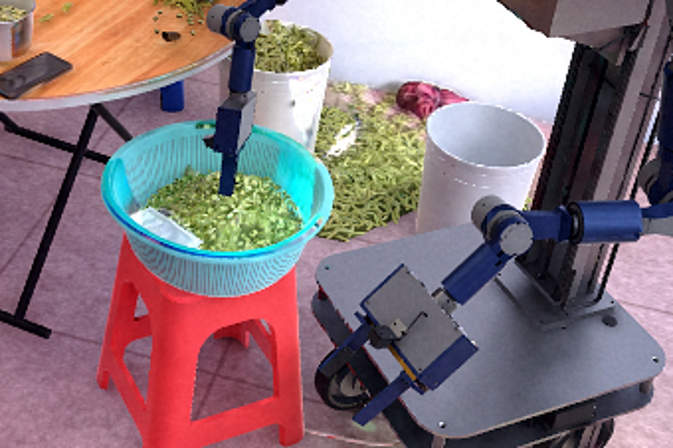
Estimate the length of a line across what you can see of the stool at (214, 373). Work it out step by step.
True size ≈ 43.6 cm
Edge pixels: (101, 352), (302, 390)
Size in the image = √((302 - 101)² + (390 - 352)²) = 205 px
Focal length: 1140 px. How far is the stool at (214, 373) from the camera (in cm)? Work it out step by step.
Depth = focal length × true size / size in the image = 1140 × 43.6 / 205 = 242.5 cm
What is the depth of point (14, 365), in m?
2.522
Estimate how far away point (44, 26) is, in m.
2.265
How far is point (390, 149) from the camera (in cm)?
330.4
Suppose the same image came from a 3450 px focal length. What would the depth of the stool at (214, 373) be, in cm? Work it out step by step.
Depth = focal length × true size / size in the image = 3450 × 43.6 / 205 = 733.8 cm
